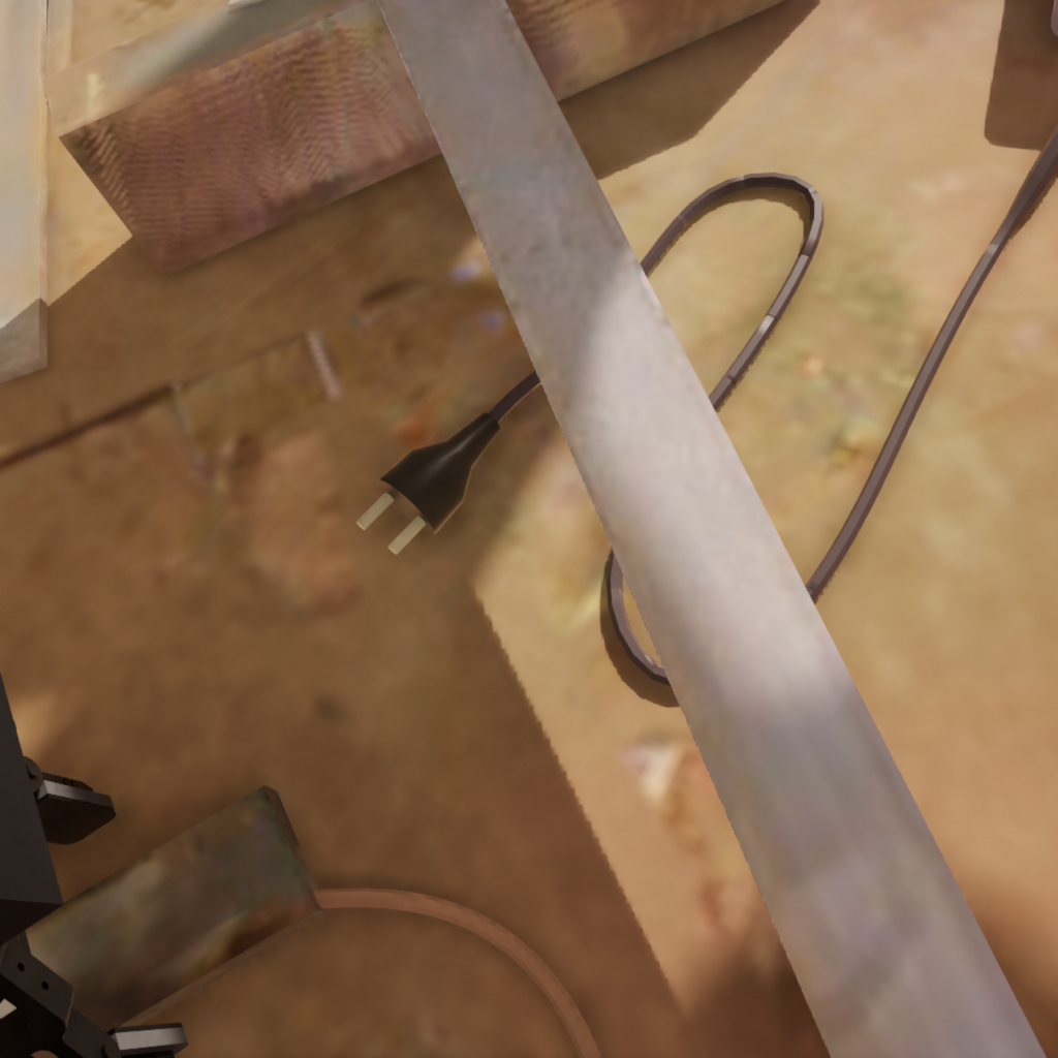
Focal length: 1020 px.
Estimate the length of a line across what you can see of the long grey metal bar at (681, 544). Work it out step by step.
Physical span ≈ 4.9 cm
Edges: (623, 574), (762, 503)
Apparent span = √((762 - 623)² + (574 - 503)²) = 156 px
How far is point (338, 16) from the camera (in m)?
0.441
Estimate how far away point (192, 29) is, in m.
0.454
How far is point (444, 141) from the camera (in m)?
0.394
